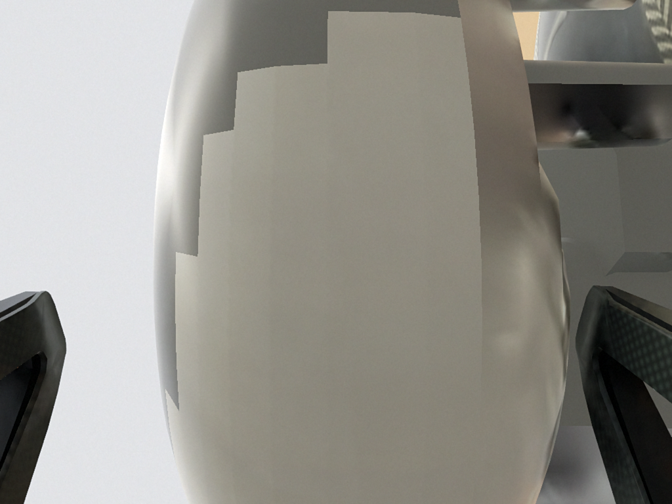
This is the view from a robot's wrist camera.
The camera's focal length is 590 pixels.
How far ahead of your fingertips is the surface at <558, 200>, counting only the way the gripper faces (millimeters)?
7 mm.
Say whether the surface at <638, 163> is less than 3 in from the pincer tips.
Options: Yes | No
No
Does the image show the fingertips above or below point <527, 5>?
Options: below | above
below
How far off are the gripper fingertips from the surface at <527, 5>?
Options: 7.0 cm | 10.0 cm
10.0 cm
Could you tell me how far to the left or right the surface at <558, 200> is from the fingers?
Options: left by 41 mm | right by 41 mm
right by 41 mm
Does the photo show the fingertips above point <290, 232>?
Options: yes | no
no
